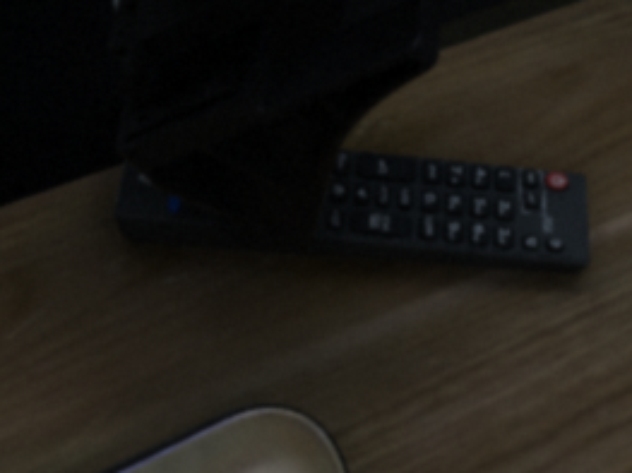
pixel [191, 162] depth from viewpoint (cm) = 45.1
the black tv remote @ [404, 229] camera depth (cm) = 50.0
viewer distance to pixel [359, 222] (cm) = 50.1
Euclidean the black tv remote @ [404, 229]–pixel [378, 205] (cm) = 1.5
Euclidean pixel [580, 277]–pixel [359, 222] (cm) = 8.1
